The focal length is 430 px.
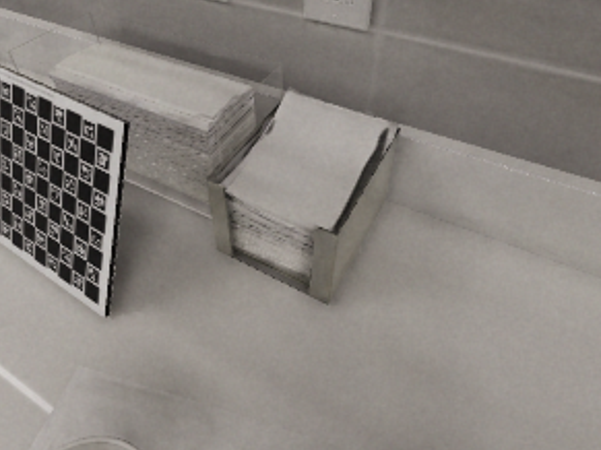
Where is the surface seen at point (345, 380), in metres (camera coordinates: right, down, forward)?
(0.038, 0.134, 0.404)

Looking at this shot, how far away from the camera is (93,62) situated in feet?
1.623

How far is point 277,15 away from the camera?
0.447 meters

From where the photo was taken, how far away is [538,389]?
1.340 ft

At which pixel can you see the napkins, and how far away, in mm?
(306, 139), 458 mm

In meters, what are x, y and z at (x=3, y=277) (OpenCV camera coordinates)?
(-0.324, 0.054, 0.453)

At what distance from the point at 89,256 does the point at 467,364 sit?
367 mm

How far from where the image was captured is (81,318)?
1.405 ft

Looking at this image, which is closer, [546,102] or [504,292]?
[546,102]

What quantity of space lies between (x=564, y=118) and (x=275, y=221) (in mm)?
282

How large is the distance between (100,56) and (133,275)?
0.281 m

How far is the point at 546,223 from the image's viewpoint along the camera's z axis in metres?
0.465

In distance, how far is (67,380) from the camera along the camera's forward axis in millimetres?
391

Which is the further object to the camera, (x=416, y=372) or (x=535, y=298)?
(x=535, y=298)

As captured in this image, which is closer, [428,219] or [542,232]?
[542,232]

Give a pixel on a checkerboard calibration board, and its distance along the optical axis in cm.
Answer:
[29,203], 42.7 cm

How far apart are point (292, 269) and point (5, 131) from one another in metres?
0.328

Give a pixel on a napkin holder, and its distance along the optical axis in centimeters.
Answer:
(333, 259), 39.3 centimeters

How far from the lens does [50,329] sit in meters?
0.420

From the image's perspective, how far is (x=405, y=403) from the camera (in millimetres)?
395
